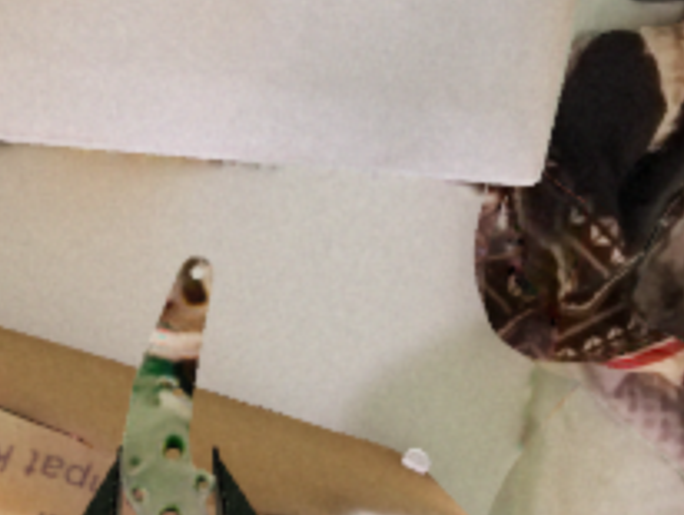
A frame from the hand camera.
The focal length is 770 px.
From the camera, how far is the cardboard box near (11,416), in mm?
About 181 mm.
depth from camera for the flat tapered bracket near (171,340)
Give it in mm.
It's roughly 130 mm from the lens.
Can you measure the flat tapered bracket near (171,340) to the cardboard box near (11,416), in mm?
The distance is about 79 mm.
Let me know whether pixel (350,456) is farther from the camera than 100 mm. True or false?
true
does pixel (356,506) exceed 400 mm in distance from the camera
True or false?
false
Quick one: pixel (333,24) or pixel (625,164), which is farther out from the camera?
Pixel (625,164).
